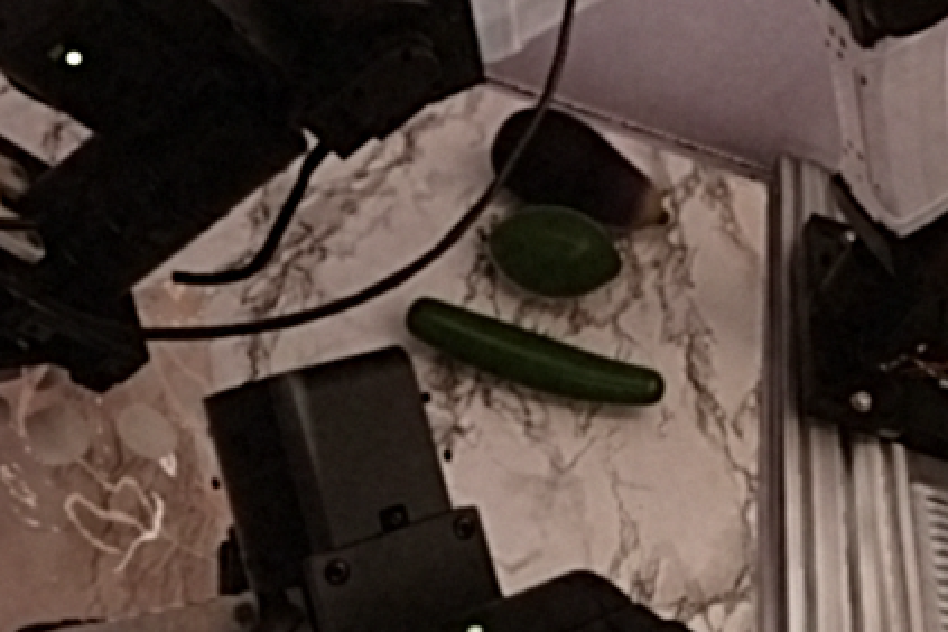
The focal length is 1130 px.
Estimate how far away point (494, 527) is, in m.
0.640
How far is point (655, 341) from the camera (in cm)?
78.3
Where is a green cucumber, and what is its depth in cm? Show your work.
Location: (451, 328)
Opposite edges: (403, 318), (659, 401)
Size in pixels = √((659 - 403)² + (401 - 318)²) = 269 px
True size ≈ 16.8 cm
Depth = focal length × true size / size in pixels = 1130 × 16.8 / 269 = 70.6 cm
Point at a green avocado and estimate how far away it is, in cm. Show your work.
Location: (550, 256)
Opposite edges: (523, 208), (582, 297)
Size in pixels = √((582 - 523)² + (297 - 208)²) = 107 px
True size ≈ 7.1 cm
Depth = focal length × true size / size in pixels = 1130 × 7.1 / 107 = 75.0 cm
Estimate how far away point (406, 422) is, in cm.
30.6
